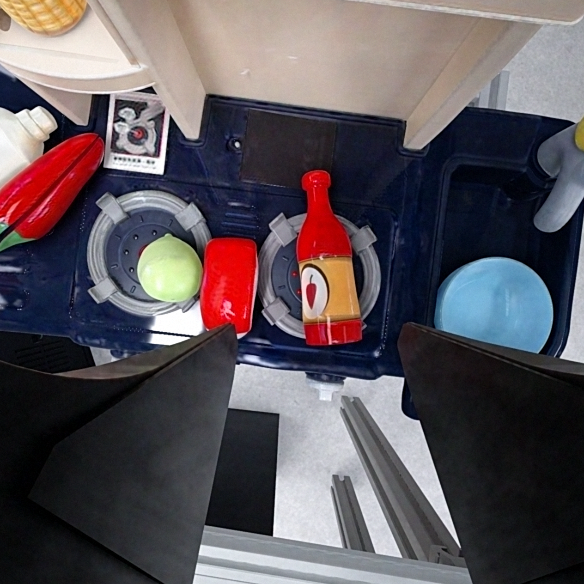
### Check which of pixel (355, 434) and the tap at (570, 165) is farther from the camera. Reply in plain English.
Pixel (355, 434), by depth.

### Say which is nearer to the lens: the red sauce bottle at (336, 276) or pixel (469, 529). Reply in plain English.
Should be pixel (469, 529).

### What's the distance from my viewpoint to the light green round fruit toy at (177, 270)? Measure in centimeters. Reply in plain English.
I'd say 19.4 centimeters.

